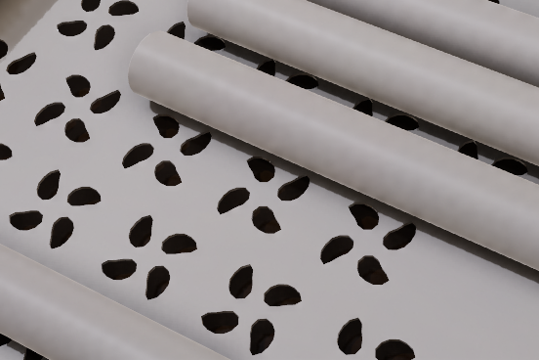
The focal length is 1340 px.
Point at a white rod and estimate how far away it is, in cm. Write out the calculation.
Position in the image: (55, 331)
Edges: (31, 349), (67, 277)
Size in the image = √((67 − 31)² + (349 − 277)²) = 80 px
Actual size ≈ 1.6 cm
Depth = focal length × actual size / size in the image = 1340 × 1.6 / 80 = 26.8 cm
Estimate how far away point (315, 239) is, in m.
0.294
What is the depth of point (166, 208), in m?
0.305
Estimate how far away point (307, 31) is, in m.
0.313
